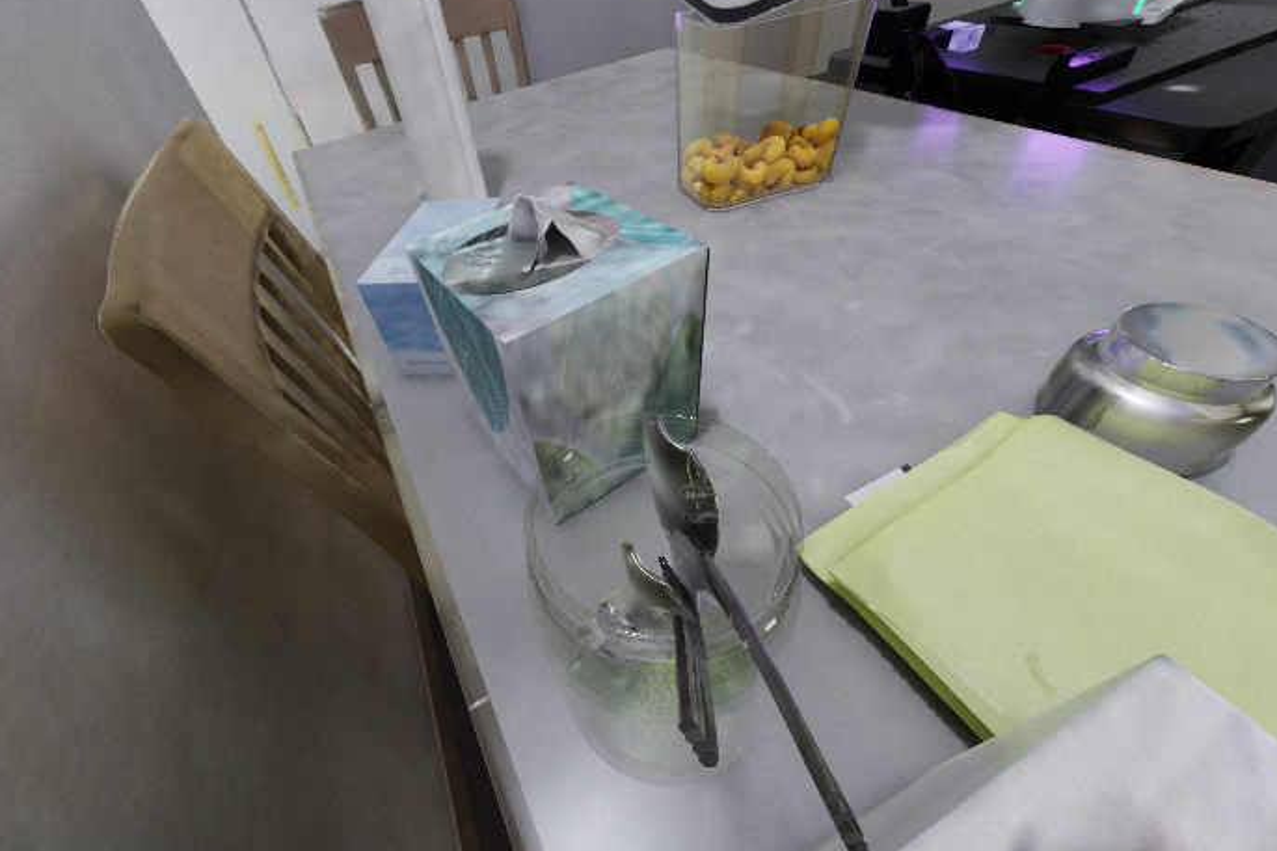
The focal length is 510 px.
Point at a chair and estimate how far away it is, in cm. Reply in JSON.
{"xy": [153, 311], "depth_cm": 25.8}
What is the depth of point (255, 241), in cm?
50.4
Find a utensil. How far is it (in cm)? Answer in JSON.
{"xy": [702, 561], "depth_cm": 10.5}
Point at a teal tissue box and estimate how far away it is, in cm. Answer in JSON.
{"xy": [618, 287], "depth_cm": 21.1}
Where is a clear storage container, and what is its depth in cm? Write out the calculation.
Position in the image: (752, 86)
Edge pixels: (676, 100), (850, 96)
Span in pixels = sqrt((850 - 676)^2 + (100 - 96)^2) = 174 px
Real span ≈ 16.0 cm
Distance = focal length * real span / span in pixels = 510 * 16.0 / 174 = 46.9 cm
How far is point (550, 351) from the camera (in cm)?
21.0
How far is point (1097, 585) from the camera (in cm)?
20.9
